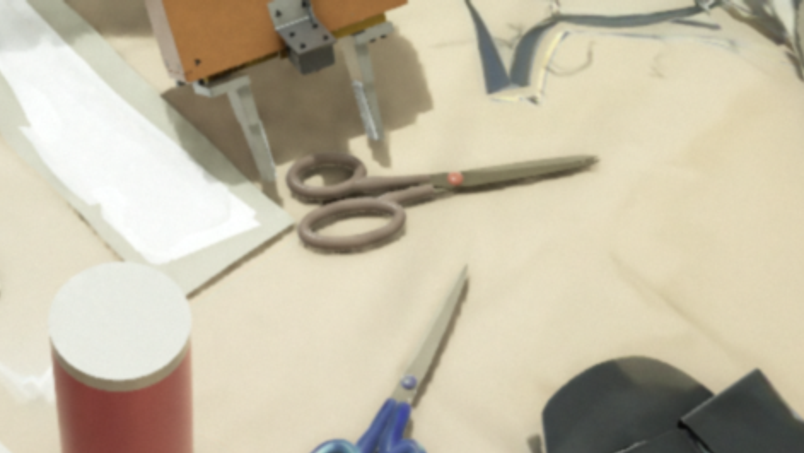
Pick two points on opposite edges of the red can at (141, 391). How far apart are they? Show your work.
Actual size ≈ 7.9 cm
Edge pixels: (54, 395), (192, 390)
Size in pixels = √((192 - 54)² + (395 - 390)²) = 138 px
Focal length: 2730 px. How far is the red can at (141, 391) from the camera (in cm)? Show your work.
Distance from the camera = focal length · actual size / size in pixels = 2730 · 7.9 / 138 = 156.3 cm
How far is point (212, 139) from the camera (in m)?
1.798
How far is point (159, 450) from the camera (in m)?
1.579
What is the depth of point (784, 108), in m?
1.818
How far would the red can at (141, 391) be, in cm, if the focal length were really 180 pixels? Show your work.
Distance from the camera = focal length · actual size / size in pixels = 180 · 7.9 / 138 = 10.3 cm
